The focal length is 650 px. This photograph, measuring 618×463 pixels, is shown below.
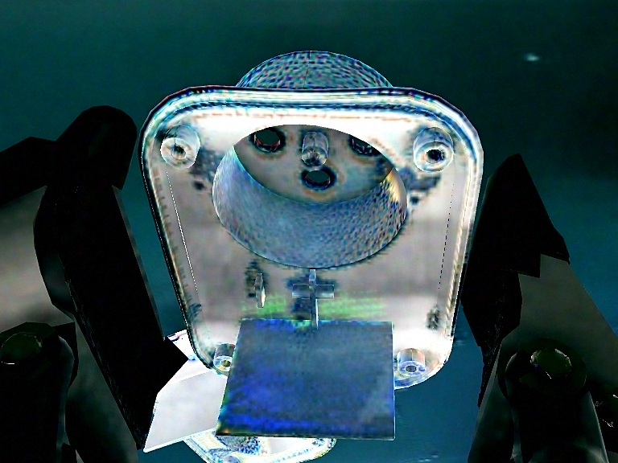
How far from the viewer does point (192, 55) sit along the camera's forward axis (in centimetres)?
17.1

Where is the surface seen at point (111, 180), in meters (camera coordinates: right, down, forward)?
(-0.031, -0.008, 0.101)

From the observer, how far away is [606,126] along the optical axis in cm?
17.6

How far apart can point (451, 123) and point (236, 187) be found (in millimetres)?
47

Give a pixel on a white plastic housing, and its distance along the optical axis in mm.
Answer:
(390, 211), 123 mm

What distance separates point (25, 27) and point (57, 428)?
13.1 cm

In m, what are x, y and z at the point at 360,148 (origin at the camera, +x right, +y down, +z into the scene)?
(0.010, -0.016, 0.127)

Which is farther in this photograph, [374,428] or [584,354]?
[374,428]

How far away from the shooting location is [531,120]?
176mm

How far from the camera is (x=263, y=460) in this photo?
25.7 centimetres

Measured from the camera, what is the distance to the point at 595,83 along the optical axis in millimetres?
168

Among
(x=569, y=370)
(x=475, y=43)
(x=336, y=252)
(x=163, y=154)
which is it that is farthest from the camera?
(x=475, y=43)

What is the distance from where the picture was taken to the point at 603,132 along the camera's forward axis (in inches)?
6.97

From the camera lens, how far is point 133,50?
172mm

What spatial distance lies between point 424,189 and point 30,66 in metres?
0.123

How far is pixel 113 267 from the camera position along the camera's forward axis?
0.348 ft

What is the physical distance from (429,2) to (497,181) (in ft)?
0.200

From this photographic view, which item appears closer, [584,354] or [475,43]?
[584,354]
